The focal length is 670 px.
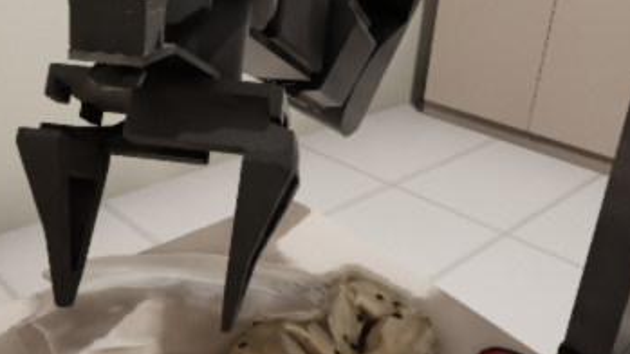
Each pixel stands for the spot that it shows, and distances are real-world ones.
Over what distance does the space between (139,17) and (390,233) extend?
6.524 ft

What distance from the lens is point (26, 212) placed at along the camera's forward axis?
77.64 inches

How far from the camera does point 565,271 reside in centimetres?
204.3

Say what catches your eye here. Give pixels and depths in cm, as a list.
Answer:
- cream polka dot fabric band (379, 327): 46.9 cm

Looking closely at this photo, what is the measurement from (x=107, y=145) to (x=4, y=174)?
176.3 centimetres

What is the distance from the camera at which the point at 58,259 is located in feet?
0.901

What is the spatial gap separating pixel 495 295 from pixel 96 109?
5.647ft

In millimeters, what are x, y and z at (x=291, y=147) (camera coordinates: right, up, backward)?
(-10, 12, -263)

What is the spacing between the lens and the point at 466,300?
6.105 ft

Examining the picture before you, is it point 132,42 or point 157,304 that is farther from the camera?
point 157,304

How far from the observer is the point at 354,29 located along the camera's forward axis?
0.487 metres

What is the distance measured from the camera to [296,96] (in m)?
0.491

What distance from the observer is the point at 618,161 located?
0.655 meters

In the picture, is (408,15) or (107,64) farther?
(408,15)

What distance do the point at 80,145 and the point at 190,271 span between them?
222 millimetres

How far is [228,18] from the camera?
0.936ft

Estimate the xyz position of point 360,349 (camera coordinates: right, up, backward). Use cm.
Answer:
(2.9, -11.7, -46.4)
